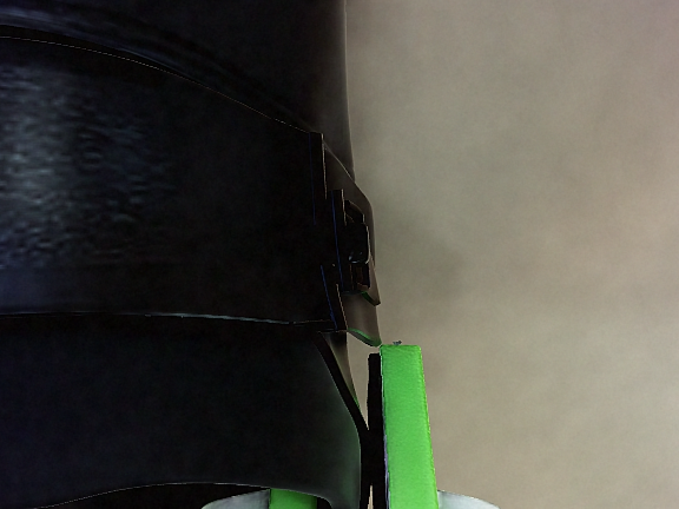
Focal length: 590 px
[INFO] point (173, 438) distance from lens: 1.8 inches
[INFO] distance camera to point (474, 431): 9.4 inches
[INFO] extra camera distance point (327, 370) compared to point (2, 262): 1.3 inches
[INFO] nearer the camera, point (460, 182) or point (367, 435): point (367, 435)
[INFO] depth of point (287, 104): 3.0 inches
